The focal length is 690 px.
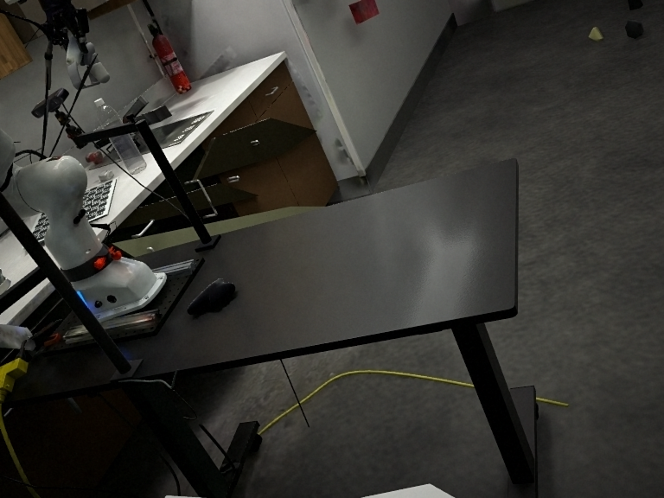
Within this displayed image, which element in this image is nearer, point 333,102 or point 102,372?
point 102,372

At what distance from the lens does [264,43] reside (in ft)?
11.261

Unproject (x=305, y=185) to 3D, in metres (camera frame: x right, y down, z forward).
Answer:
(-0.131, -0.315, 3.440)

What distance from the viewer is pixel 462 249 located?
1.377m

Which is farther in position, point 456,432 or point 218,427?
point 218,427

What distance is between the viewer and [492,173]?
5.245 ft

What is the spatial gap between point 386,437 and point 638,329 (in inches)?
33.38

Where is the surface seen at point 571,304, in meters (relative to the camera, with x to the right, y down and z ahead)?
(0.812, 0.189, 2.356)

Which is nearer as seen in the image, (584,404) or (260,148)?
(584,404)

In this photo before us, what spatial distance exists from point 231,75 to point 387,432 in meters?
2.014

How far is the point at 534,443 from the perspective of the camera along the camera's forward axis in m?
1.829

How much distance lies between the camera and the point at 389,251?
1.484 m

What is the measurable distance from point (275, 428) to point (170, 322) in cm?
95.2

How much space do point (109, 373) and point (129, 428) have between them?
1325 mm

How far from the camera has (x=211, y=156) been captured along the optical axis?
108.24 inches

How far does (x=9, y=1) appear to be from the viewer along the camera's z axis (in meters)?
1.645

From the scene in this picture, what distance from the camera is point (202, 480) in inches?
80.04
